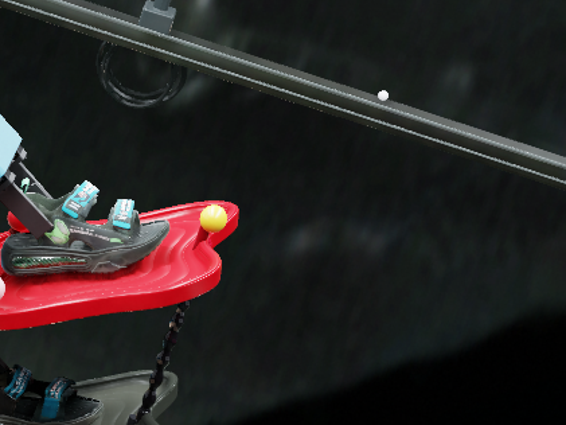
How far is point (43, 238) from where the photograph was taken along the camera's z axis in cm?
406.4

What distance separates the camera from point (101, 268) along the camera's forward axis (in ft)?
13.285

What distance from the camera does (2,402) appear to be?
4.137 metres

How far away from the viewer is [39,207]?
4.062m

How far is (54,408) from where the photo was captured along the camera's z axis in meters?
4.125

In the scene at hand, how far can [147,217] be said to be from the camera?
166.25 inches

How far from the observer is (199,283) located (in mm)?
3970

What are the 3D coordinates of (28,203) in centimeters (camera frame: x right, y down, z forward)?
(-28.1, -1.0, 404.4)

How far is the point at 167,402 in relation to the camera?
4.208 m
